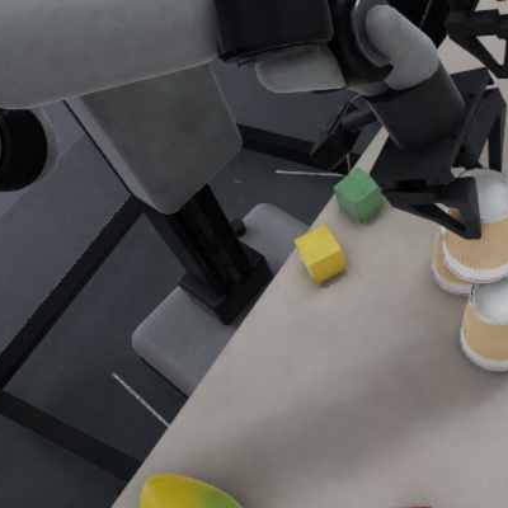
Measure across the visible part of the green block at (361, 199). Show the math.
Physical size ≈ 5.2 cm
Endpoints: (343, 179), (373, 213)
Size in the image = sqrt((373 - 343)^2 + (213 - 179)^2) = 45 px
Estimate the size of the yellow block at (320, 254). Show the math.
Physical size ≈ 5.3 cm
Endpoints: (309, 231), (331, 275)
Size in the image = sqrt((331 - 309)^2 + (275 - 231)^2) = 49 px
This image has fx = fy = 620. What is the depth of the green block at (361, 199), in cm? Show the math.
Depth = focal length * physical size / size in the image = 620 * 5.2 / 45 = 71.6 cm
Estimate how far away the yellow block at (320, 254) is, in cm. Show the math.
Depth = focal length * physical size / size in the image = 620 * 5.3 / 49 = 67.1 cm
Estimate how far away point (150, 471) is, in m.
0.588
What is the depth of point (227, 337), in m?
1.336
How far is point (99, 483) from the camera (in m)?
1.401
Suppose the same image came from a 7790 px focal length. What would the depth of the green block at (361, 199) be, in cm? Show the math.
Depth = focal length * physical size / size in the image = 7790 * 5.2 / 45 = 900.2 cm
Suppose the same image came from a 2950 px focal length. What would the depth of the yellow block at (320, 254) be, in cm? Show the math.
Depth = focal length * physical size / size in the image = 2950 * 5.3 / 49 = 319.1 cm
